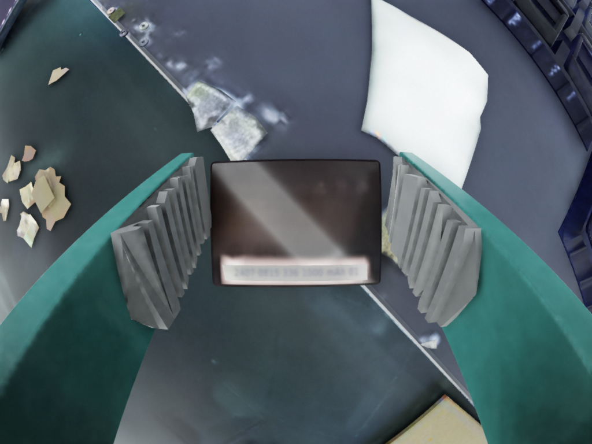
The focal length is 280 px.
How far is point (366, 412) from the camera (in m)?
0.152
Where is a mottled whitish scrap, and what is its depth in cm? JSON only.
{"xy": [233, 132], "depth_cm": 11.8}
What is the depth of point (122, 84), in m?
0.142
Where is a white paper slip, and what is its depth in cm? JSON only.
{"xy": [413, 103], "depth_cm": 12.4}
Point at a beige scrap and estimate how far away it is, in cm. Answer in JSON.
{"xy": [41, 196], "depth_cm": 13.4}
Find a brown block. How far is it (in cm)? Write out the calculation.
Position in the image: (252, 221)
Opposite edges: (211, 223), (381, 223)
Size in the image = 381 - 211 = 170 px
Real size ≈ 5.3 cm
Depth = focal length × real size / size in the image = 280 × 5.3 / 170 = 8.7 cm
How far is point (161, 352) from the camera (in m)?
0.144
